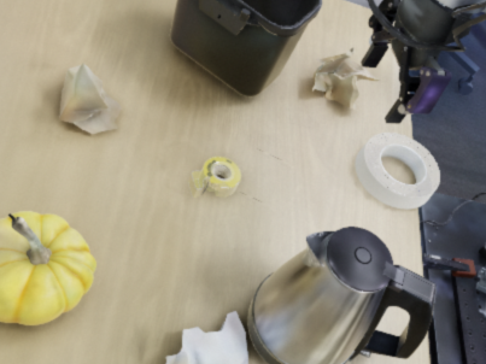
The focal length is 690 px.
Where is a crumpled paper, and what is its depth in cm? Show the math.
Location: (98, 104)
Endpoints: (61, 95), (118, 102)
Size in the image = sqrt((118 - 61)^2 + (102 - 95)^2) = 57 px
Real size: about 7.6 cm
Depth = focal length * real size / size in the image = 690 * 7.6 / 57 = 92.0 cm
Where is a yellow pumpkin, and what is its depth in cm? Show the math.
Location: (37, 258)
Endpoints: (4, 218), (54, 317)
Size in the image = sqrt((54 - 4)^2 + (317 - 218)^2) = 111 px
Real size: about 12.2 cm
Depth = focal length * real size / size in the image = 690 * 12.2 / 111 = 75.8 cm
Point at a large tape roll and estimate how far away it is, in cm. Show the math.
Location: (409, 199)
Endpoints: (367, 141), (428, 201)
Size in the image = sqrt((428 - 367)^2 + (201 - 141)^2) = 86 px
Real size: about 13.1 cm
Depth = focal length * real size / size in the image = 690 * 13.1 / 86 = 105.1 cm
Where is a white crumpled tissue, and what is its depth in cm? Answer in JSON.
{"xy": [221, 358], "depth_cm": 78.5}
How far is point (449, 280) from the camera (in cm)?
114.0
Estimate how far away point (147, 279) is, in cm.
83.1
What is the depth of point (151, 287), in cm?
82.7
